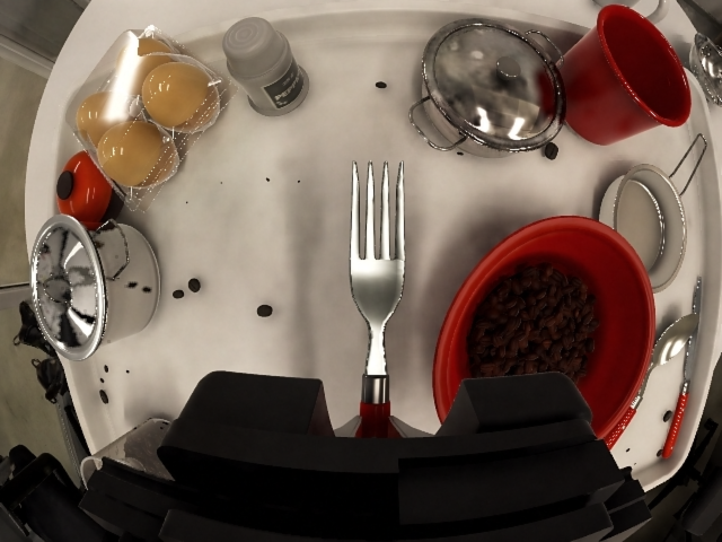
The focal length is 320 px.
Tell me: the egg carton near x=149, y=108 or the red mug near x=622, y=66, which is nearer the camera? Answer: the egg carton
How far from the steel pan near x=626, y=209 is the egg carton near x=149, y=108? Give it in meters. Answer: approx. 0.344m
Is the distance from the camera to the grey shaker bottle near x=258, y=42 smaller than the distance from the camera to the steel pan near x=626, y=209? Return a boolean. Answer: true
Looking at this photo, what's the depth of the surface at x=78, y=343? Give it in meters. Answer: approx. 0.155m
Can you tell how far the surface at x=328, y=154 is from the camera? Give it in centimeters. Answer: approx. 20.6cm
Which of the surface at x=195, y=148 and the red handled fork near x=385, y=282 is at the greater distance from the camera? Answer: the surface at x=195, y=148
